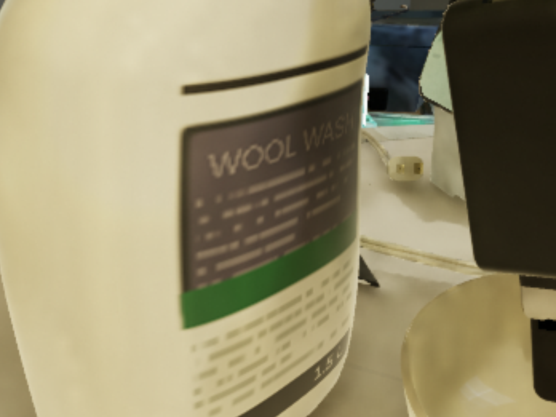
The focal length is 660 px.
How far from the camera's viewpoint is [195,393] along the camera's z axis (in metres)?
0.19

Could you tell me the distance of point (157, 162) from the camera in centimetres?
16.0

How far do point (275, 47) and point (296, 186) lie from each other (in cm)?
4.2

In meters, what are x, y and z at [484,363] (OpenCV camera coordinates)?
(0.076, 0.057, 0.239)

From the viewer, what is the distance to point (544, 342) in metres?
0.17

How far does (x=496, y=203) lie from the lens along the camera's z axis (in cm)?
13.6

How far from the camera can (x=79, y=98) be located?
5.99 inches

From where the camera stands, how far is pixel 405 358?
193 millimetres

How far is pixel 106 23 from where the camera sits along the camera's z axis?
149 millimetres

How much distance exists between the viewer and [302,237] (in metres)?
0.20

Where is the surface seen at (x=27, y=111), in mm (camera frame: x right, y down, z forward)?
(-59, -23, 160)

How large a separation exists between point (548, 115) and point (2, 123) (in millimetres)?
128

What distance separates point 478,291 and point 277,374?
81 millimetres
